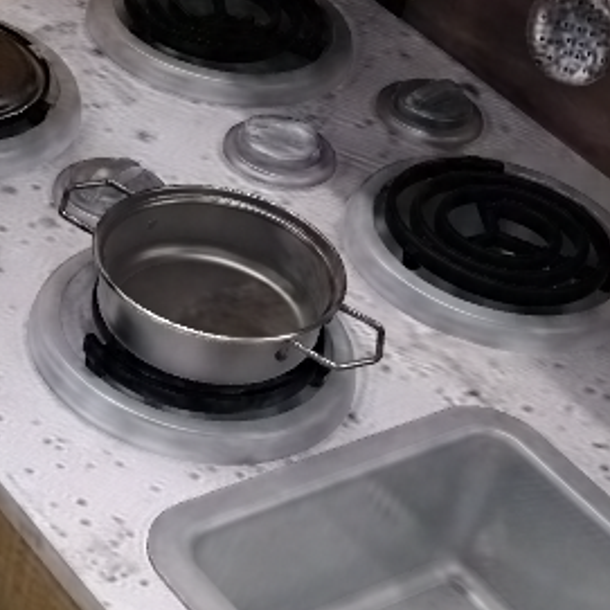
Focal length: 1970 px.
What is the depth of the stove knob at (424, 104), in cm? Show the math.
Actual span ≈ 3.9 cm
Opposite edges: (394, 104), (472, 104)
Span in the image = 472 − 394 = 78 px
Distance = focal length × actual span / span in the image = 1970 × 3.9 / 78 = 98.5 cm
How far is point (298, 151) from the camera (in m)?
0.90
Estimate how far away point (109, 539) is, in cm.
70.7
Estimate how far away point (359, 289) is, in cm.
84.6
